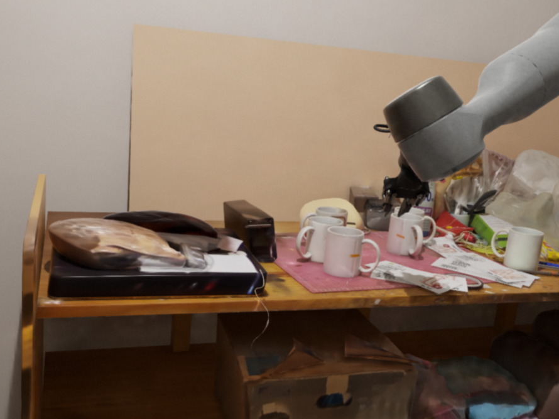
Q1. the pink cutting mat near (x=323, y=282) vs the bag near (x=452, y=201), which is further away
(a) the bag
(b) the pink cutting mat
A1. a

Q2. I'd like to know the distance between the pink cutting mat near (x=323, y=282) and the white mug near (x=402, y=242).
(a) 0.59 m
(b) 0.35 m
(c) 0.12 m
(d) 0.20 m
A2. b

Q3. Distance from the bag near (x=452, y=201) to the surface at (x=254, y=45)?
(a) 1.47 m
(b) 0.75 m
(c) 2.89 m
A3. b

